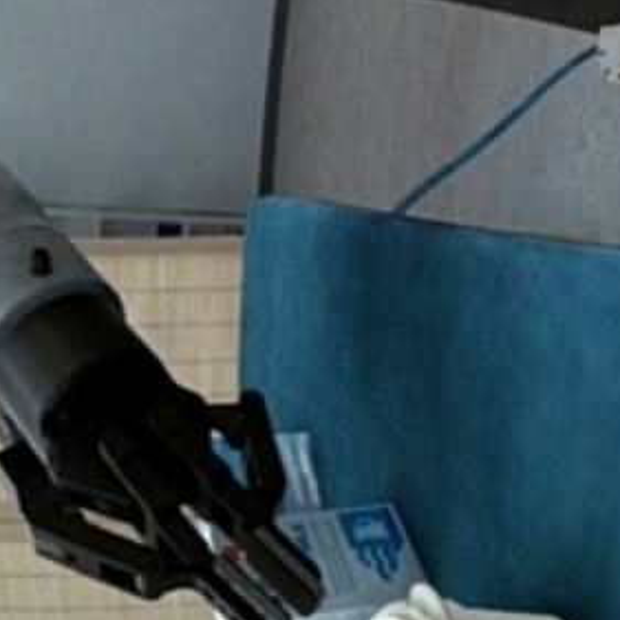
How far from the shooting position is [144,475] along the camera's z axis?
28.0 centimetres

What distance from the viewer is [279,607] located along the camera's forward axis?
25.2cm

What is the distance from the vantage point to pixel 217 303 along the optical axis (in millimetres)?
1087

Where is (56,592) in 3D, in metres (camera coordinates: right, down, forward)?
(-0.433, 0.474, 1.070)

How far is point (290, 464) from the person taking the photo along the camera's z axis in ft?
1.723

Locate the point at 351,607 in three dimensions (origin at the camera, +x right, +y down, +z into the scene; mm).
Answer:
(16, 146, 323)

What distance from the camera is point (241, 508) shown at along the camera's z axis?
283 mm

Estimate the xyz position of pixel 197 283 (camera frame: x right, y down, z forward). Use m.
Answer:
(-0.173, -0.038, 1.073)

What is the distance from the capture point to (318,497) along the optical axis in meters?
0.517

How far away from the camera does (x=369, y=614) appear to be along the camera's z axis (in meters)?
0.331

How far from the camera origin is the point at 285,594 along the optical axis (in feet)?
0.901

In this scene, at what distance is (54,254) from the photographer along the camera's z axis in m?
0.332
